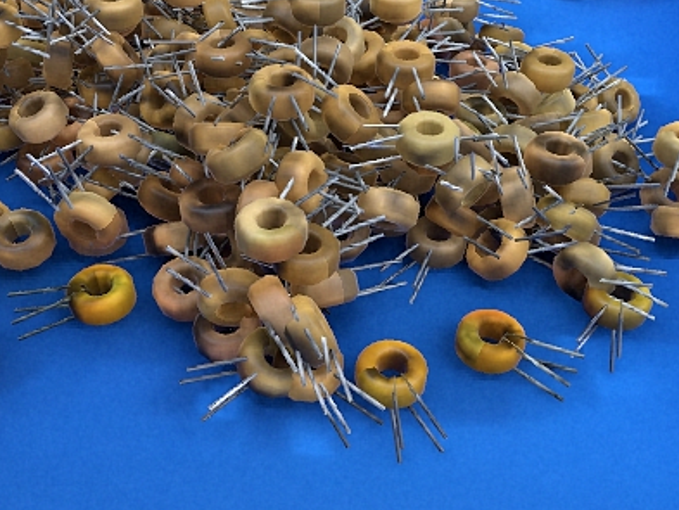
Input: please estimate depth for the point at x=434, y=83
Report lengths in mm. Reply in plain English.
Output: I'd estimate 119 mm.
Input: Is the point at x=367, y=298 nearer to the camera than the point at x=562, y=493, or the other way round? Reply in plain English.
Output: The point at x=562, y=493 is nearer the lens.
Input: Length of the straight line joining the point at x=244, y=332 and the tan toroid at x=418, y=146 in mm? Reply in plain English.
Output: Approximately 37 mm.
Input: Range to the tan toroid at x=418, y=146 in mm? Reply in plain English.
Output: I'd say 109 mm.
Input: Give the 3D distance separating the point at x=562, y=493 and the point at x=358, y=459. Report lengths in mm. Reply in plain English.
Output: ~26 mm
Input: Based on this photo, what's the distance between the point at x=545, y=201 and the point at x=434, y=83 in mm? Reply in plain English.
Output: Somewhere around 26 mm.
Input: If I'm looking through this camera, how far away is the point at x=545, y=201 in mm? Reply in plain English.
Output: The depth is 114 mm.
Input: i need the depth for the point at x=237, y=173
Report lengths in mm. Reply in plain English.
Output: Its depth is about 105 mm.
